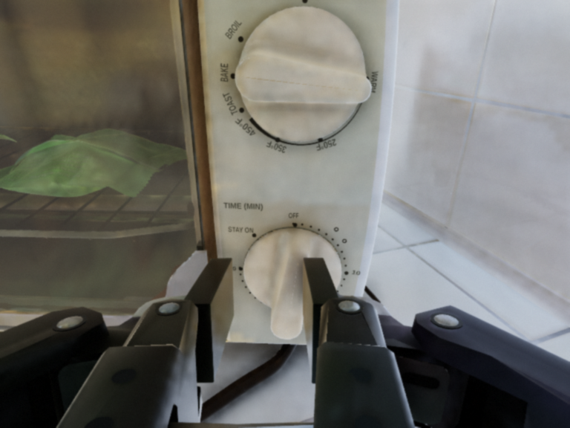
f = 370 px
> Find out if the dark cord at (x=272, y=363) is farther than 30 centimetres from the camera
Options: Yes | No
No
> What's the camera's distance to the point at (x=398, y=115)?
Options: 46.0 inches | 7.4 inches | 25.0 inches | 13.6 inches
13.6 inches
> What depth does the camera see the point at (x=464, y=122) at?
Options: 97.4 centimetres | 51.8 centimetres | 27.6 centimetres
27.6 centimetres
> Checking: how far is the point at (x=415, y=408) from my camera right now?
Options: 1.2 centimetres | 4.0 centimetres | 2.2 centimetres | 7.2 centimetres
7.2 centimetres
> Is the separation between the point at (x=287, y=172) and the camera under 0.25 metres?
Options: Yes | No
Yes
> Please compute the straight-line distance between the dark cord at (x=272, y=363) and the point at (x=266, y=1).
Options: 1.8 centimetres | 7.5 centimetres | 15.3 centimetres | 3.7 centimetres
15.3 centimetres
